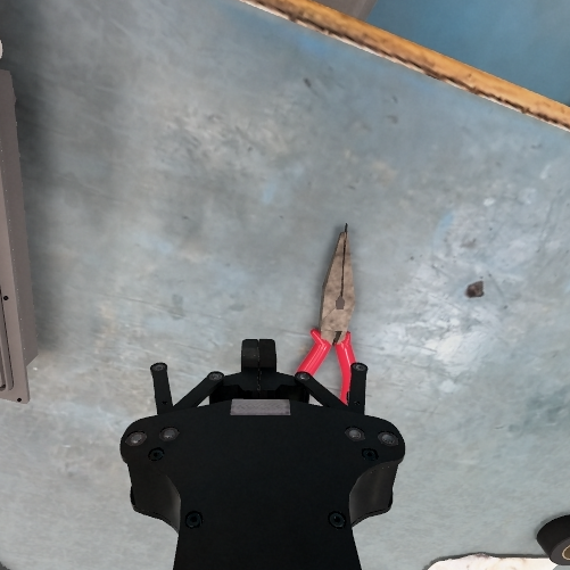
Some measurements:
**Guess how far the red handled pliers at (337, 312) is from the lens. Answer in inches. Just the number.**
10.0

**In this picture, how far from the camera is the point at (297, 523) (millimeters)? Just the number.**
89

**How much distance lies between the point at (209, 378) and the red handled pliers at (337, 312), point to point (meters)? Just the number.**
0.128

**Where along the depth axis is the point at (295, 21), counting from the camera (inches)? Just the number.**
7.6

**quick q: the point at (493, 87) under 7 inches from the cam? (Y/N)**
N.

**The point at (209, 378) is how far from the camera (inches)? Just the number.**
5.7

